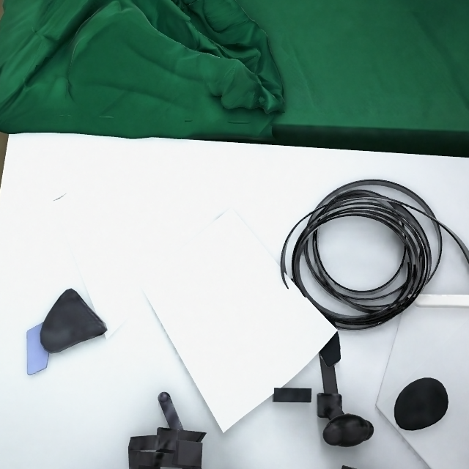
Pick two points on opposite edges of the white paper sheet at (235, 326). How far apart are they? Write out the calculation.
Real size ~ 27.2 cm
Edge pixels: (176, 252), (283, 385)
Apparent size = sqrt((283 - 176)**2 + (385 - 252)**2) = 171 px
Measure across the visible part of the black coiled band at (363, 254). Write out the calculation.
Real size ~ 24.1 cm
Edge pixels: (296, 286), (438, 219)
Apparent size = sqrt((438 - 296)**2 + (286 - 219)**2) = 157 px
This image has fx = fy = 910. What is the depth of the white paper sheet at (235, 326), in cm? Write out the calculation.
Distance from the camera = focal length * real size / apparent size = 910 * 27.2 / 171 = 144.7 cm
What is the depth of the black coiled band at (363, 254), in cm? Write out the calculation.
Distance from the camera = focal length * real size / apparent size = 910 * 24.1 / 157 = 139.7 cm
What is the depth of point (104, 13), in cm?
152.2
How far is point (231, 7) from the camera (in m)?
1.493
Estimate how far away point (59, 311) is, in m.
1.481
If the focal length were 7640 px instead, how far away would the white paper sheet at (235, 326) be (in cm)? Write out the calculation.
Distance from the camera = focal length * real size / apparent size = 7640 * 27.2 / 171 = 1215.3 cm
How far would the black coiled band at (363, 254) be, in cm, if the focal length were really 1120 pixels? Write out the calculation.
Distance from the camera = focal length * real size / apparent size = 1120 * 24.1 / 157 = 171.9 cm
